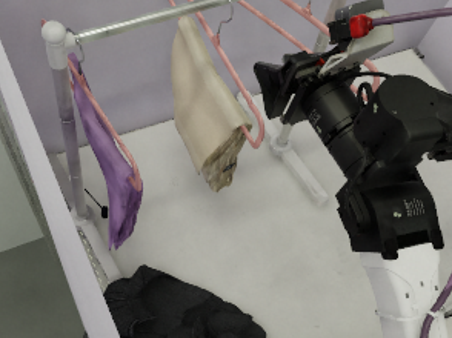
The overall length of the beige cloth garment located at 192,71 works out to 26.7 cm.
